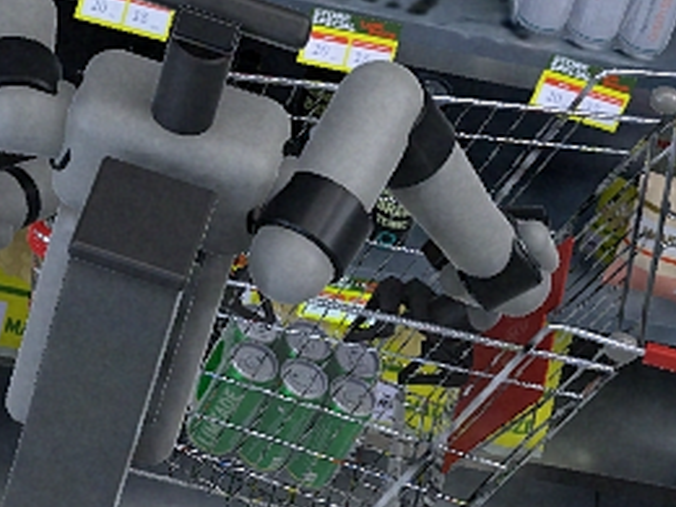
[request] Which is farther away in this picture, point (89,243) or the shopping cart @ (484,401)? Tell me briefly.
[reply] The farther one is the shopping cart @ (484,401).
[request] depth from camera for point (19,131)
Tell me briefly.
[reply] Depth: 383 cm.
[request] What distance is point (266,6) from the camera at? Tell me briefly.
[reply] It's about 375 cm away.
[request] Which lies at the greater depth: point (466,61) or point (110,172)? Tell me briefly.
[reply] Point (466,61), I'd say.
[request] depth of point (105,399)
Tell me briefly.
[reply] About 383 cm.
